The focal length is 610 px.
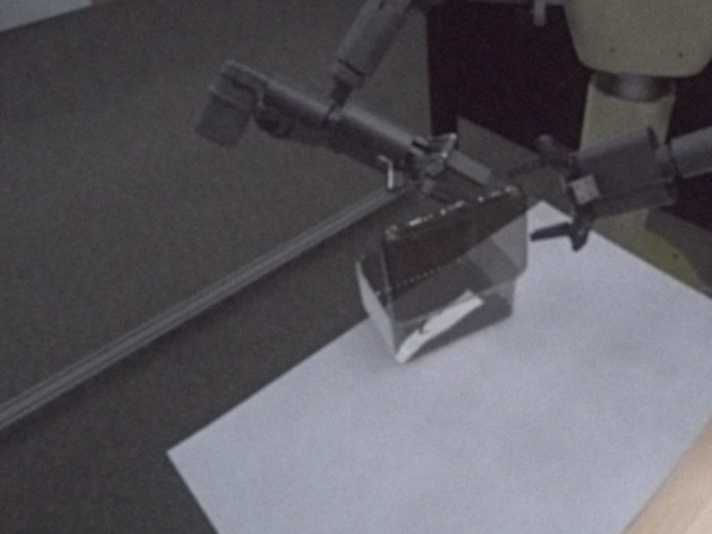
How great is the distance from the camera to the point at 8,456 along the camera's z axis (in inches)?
71.69

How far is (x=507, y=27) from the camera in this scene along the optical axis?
2.259m

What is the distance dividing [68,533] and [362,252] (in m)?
1.108

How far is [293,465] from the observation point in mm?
895

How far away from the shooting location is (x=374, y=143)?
0.754 meters

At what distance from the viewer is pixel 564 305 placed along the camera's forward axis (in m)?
1.023

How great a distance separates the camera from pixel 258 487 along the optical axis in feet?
2.892

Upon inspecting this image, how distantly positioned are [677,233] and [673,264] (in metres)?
0.645

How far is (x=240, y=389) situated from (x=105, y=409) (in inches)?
14.34

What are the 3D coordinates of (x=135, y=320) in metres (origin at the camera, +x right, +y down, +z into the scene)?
(-0.679, 0.153, 2.111)

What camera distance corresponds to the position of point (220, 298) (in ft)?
6.786

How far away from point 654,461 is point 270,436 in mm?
538

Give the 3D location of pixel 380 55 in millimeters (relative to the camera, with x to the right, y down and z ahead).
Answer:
(45, -361, 1004)

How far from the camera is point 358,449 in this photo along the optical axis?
89.6 cm

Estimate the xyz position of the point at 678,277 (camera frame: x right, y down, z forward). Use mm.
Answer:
(840, 28, 1476)

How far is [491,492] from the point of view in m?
0.820

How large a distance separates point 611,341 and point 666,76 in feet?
1.524

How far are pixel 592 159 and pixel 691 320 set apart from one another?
43.7cm
